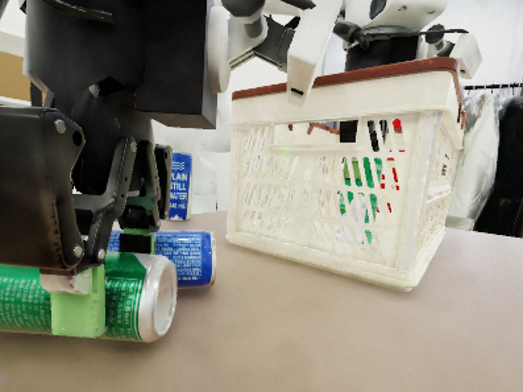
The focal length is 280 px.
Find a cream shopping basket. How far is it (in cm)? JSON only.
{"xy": [301, 151], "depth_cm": 32.9}
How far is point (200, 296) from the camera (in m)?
0.24
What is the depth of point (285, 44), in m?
0.14
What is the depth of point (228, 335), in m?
0.19
